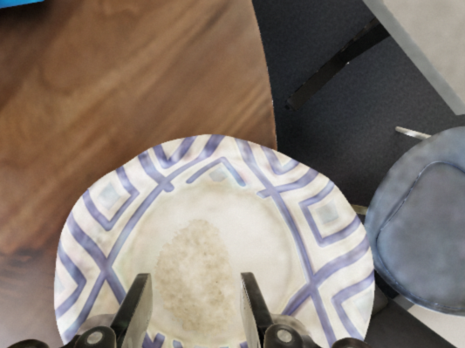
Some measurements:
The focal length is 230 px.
the pale grains maximum length	69 mm
the pale grains width estimate	49 mm
